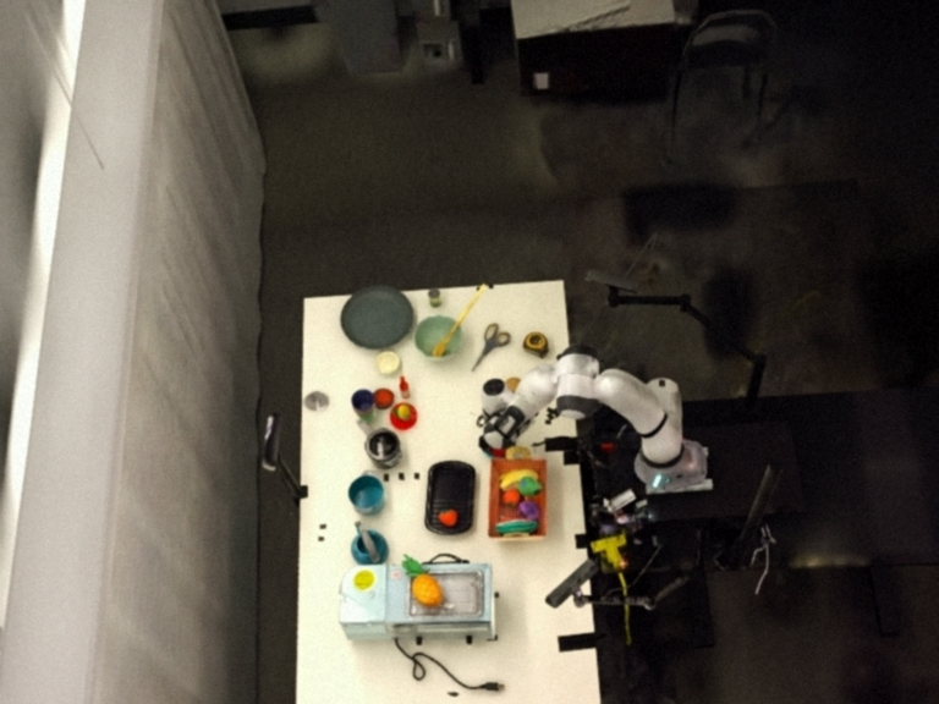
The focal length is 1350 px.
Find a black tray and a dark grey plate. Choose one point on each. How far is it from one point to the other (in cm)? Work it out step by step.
Black tray: pixel (445, 480), depth: about 438.4 cm
Dark grey plate: pixel (378, 309), depth: about 472.0 cm
Gap in the image plane: about 61.8 cm
Depth gap = 472.0 - 438.4 = 33.6 cm
Straight-line distance = sqrt(gap in the image plane^2 + depth gap^2) = sqrt(61.8^2 + 33.6^2) = 70.3 cm
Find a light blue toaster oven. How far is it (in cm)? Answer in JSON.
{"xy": [385, 593], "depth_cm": 399.3}
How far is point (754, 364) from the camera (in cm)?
411.1
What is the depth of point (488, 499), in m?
4.345
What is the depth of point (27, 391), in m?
2.810
